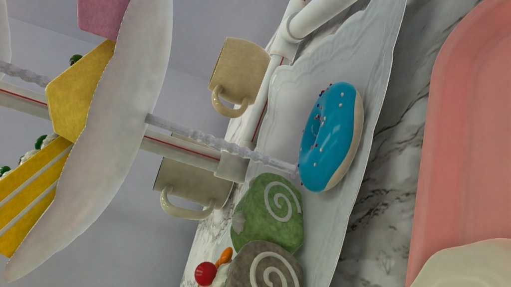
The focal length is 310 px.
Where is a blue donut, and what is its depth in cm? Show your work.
Position in the image: (333, 128)
Edges: (312, 191), (349, 82)
Size in the image = √((349 − 312)² + (191 − 82)²) = 115 px
Real size ≈ 6.5 cm
Depth = focal length × real size ÷ size in the image = 310 × 6.5 ÷ 115 = 17.5 cm
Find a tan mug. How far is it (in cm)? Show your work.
Position in the image: (245, 76)
Edges: (222, 115), (250, 41)
Size in the image = √((250 − 222)² + (115 − 41)²) = 79 px
Real size ≈ 12.3 cm
Depth = focal length × real size ÷ size in the image = 310 × 12.3 ÷ 79 = 48.3 cm
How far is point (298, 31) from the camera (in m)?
0.348
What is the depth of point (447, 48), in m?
0.128
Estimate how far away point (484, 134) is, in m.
0.112
